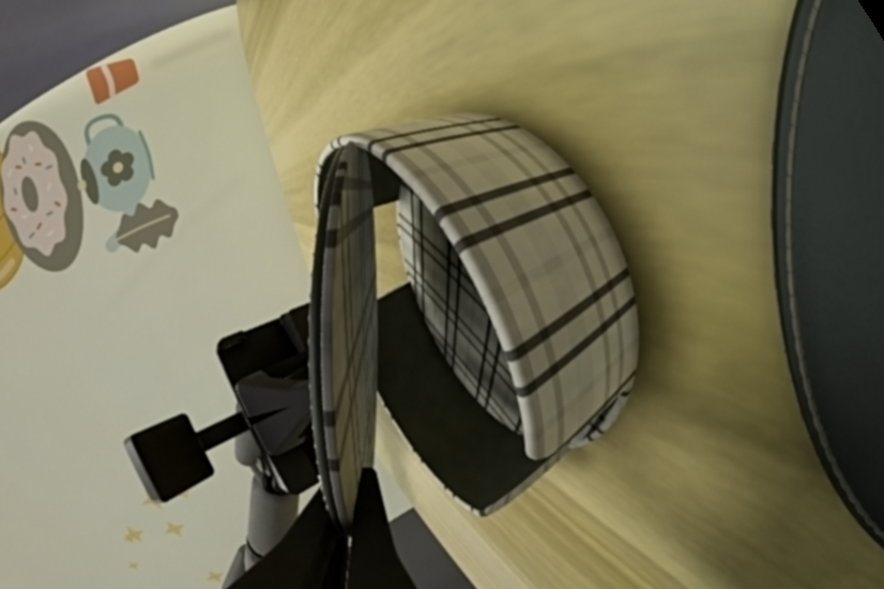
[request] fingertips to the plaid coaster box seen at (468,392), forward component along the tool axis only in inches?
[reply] Approx. 2.5 inches.
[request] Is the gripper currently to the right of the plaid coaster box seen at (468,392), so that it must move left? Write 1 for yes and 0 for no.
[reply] 0
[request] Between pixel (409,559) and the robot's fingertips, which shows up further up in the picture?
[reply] The robot's fingertips.
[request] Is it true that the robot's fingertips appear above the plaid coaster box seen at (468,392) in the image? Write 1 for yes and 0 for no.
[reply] 0.
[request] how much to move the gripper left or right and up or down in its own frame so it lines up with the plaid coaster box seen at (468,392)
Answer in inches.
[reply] Right by 1.6 inches, down by 0.8 inches.
